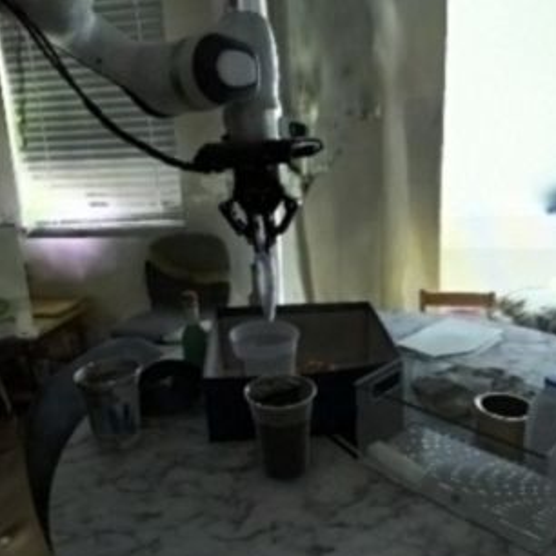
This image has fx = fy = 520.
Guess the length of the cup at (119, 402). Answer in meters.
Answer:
about 0.141 m
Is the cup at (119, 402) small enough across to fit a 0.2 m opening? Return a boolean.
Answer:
true
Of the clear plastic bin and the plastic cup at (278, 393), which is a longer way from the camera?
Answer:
the plastic cup
